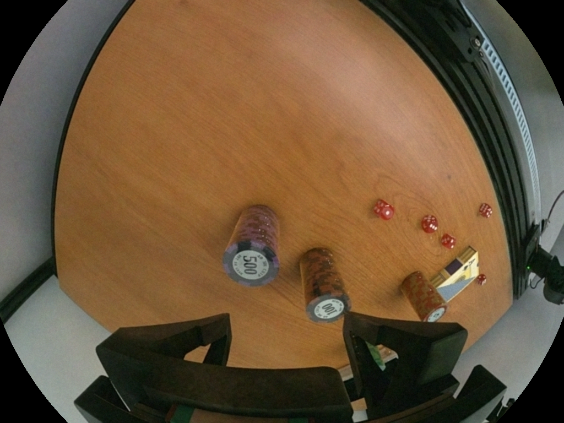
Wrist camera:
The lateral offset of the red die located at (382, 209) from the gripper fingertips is 0.09 m to the right.
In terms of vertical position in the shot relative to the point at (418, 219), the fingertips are further down.
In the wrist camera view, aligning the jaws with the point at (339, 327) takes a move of 0.08 m to the right and 0.11 m down.
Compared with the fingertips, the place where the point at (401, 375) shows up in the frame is lower.
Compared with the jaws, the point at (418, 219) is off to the right.
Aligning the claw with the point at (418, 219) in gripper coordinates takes 0.15 m to the right and 0.06 m up.
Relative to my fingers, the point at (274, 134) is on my left.
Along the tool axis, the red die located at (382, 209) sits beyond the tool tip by 0.07 m.
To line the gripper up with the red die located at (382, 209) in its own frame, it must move 0.07 m up.
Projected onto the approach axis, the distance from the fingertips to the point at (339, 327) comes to 0.15 m.
